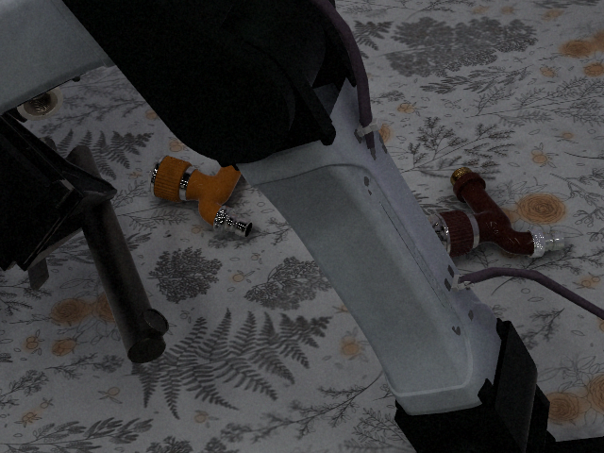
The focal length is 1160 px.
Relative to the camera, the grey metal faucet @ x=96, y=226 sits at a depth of 82.6 cm.
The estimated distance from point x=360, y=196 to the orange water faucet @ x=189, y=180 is 45.5 cm.
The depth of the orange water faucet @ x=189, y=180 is 100.1 cm.
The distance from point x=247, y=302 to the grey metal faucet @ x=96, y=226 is 15.7 cm.
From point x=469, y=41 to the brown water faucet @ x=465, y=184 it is 25.2 cm.
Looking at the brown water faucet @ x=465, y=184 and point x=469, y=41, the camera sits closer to the brown water faucet @ x=465, y=184.
